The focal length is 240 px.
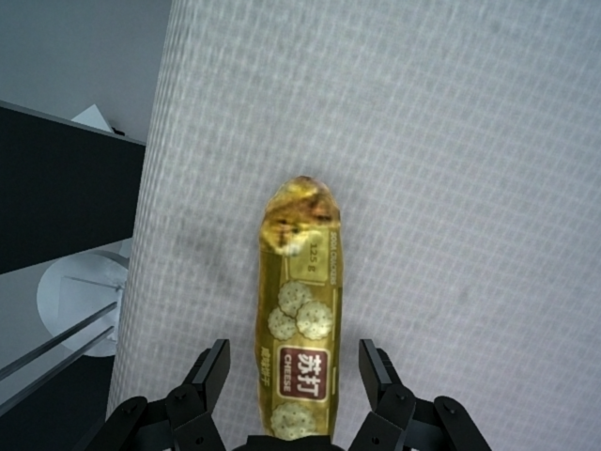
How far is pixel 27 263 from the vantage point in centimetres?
23.0

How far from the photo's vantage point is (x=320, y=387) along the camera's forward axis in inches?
5.75

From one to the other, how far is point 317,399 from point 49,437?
21.47 inches

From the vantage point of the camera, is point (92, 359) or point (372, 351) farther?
point (92, 359)

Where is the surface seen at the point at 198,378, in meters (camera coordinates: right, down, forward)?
(-0.049, 0.074, 0.117)

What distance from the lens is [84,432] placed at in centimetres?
41.6

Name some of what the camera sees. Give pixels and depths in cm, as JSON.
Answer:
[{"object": "golden snack packet", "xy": [292, 366], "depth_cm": 14.3}]

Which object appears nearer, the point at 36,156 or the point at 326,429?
the point at 326,429

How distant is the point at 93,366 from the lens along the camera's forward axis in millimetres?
531

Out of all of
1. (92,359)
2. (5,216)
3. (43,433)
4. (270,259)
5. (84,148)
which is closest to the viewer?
(270,259)

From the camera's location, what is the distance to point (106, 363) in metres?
0.549

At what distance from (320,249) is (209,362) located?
0.276ft

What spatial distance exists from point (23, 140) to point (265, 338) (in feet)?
0.824

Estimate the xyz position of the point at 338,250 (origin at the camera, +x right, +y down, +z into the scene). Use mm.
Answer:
(22, 14, 136)

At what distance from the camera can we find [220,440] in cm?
8.2

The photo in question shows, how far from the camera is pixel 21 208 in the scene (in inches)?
8.27

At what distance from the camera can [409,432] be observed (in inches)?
3.95

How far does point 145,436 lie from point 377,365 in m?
0.107
